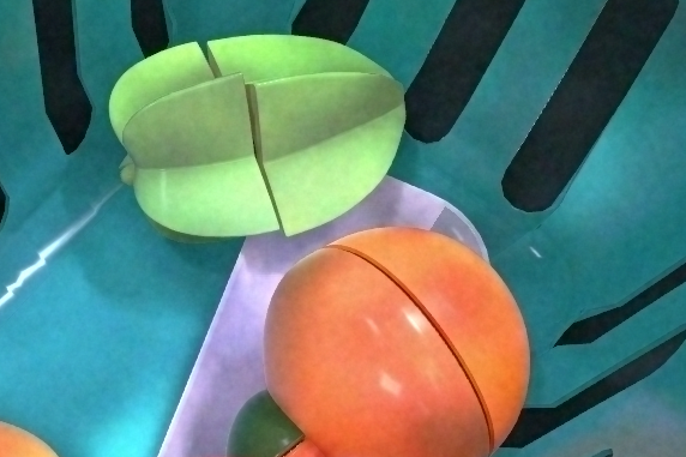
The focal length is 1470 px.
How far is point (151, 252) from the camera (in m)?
0.347
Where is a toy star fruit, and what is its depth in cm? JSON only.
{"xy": [194, 122], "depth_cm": 31.7}
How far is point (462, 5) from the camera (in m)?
0.401
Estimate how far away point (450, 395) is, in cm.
28.5
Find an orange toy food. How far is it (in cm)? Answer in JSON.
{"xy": [387, 359], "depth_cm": 28.3}
